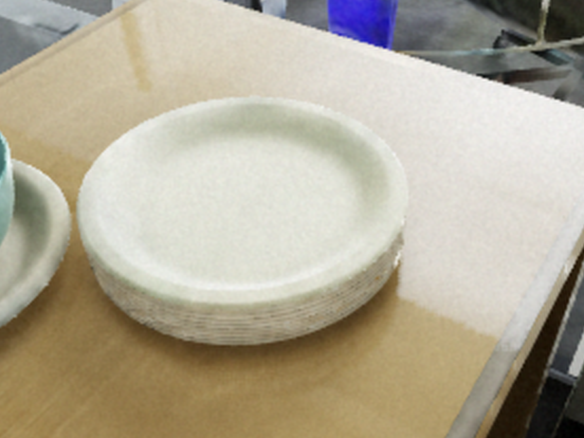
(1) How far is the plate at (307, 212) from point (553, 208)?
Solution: 19.5cm
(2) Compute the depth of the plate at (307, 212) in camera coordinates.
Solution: 50.5cm
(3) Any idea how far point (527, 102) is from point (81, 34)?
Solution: 45.2cm
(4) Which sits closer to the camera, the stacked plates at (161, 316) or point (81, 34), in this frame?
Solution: the stacked plates at (161, 316)
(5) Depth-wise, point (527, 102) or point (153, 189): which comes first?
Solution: point (153, 189)
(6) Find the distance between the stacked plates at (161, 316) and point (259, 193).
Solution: 12.5cm
